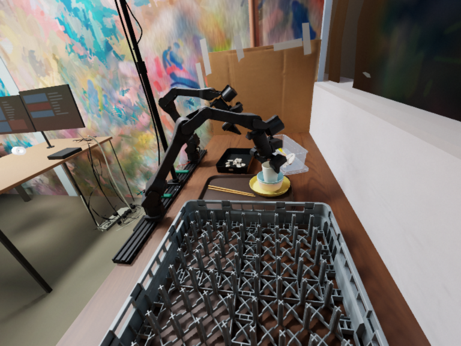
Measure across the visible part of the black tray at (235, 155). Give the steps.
Actual size ≈ 19.6 cm
Edge pixels: (219, 159), (252, 161)
Size in the image = √((252 − 219)² + (161 − 159)²) = 33 px
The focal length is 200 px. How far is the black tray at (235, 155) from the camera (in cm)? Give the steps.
Depth = focal length × actual size / size in the image = 200 × 19.6 / 33 = 118.8 cm
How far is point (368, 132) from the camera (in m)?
0.630
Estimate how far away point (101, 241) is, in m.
1.781
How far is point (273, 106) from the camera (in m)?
1.517
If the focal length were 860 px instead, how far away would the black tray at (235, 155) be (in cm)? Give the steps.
Depth = focal length × actual size / size in the image = 860 × 19.6 / 33 = 510.8 cm
